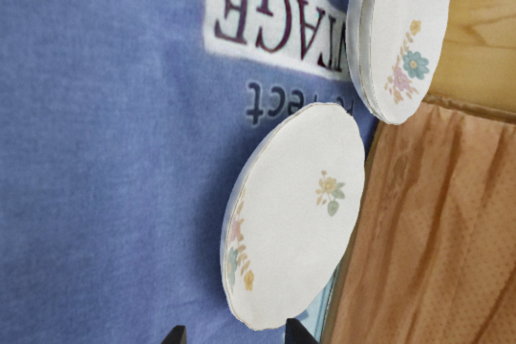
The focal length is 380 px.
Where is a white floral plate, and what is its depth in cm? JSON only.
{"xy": [273, 270], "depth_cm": 20.3}
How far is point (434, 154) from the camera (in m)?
0.309
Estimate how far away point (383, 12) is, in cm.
21.3
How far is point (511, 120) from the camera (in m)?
0.294
